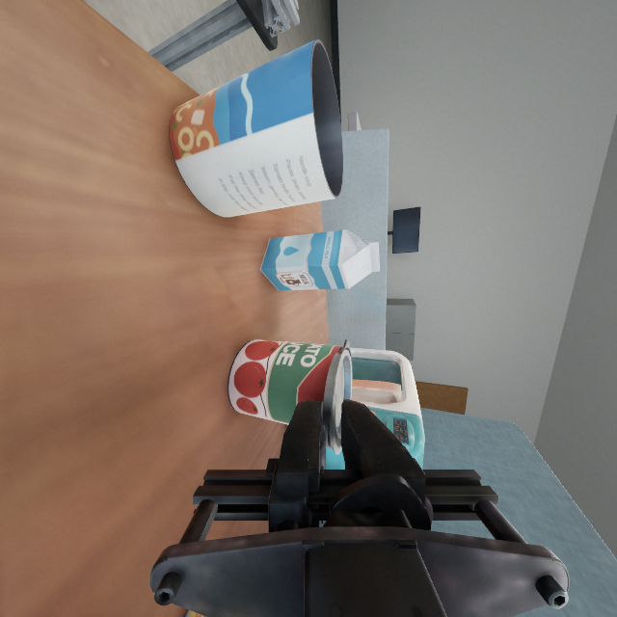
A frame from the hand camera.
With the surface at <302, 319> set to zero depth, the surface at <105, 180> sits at -20cm.
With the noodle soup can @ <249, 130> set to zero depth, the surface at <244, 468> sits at 8cm.
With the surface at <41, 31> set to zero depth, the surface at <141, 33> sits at 61cm.
